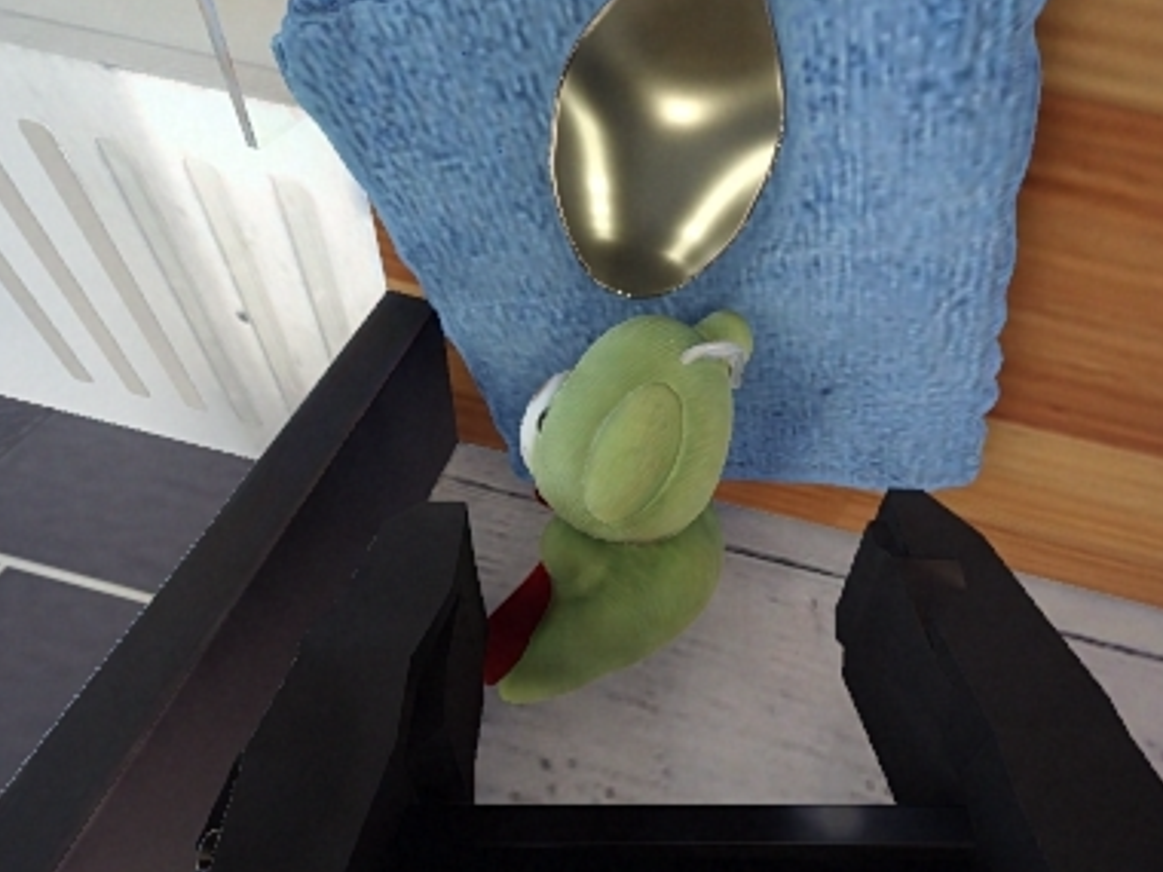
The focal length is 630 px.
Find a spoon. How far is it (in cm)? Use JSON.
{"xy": [659, 209], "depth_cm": 9.7}
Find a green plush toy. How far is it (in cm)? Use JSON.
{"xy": [619, 451], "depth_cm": 7.9}
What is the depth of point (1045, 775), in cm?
5.8
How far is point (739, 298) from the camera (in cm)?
11.0
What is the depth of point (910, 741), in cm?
7.7
